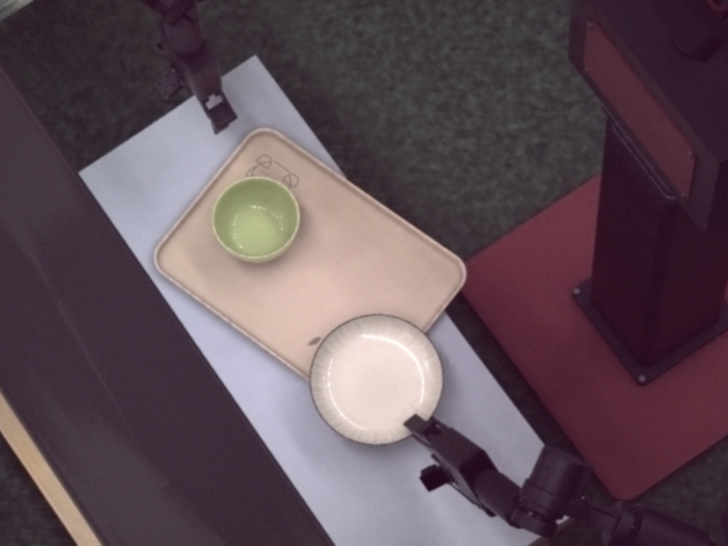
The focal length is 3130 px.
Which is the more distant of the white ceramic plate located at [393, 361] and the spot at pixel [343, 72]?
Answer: the spot at pixel [343, 72]
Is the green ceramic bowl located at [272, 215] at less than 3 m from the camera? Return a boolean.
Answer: false
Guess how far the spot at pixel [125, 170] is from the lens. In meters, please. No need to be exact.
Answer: around 4.4 m
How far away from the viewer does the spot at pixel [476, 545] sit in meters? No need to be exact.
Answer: around 4.2 m
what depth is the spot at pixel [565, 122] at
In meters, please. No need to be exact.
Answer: around 5.1 m
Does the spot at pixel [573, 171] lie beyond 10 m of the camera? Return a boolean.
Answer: false
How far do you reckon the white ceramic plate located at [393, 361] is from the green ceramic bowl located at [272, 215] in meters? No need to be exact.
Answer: around 0.3 m
